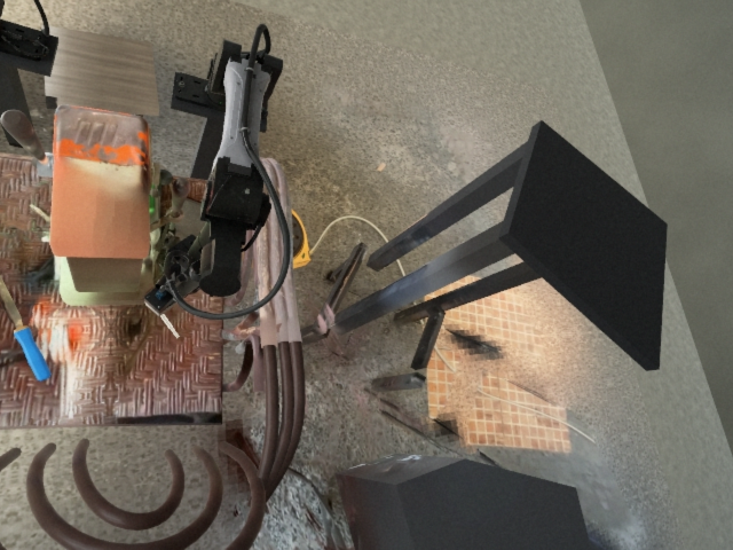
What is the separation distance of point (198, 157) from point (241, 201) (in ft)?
2.436

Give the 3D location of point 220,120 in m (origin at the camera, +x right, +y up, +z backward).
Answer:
(-0.352, 0.369, -1.064)

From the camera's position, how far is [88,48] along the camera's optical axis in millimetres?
1150

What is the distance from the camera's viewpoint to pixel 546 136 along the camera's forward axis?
0.761 meters

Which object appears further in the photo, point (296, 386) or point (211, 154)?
point (211, 154)

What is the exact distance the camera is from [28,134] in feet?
1.769

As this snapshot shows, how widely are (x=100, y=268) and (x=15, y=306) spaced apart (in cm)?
21.7

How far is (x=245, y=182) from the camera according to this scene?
1.996ft

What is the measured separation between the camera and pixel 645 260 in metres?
0.786

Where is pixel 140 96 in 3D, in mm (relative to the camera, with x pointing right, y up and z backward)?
(-609, 478, -1179)

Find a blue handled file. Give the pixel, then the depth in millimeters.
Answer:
(44, 371), 744 millimeters

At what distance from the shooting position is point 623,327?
0.703 meters

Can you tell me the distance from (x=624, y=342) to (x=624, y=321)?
0.031 metres

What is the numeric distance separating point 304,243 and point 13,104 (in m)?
0.805

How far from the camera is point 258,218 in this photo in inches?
25.13

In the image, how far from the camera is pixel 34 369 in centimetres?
73.9

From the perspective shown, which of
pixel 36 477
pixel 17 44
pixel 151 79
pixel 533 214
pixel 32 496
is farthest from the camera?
pixel 151 79
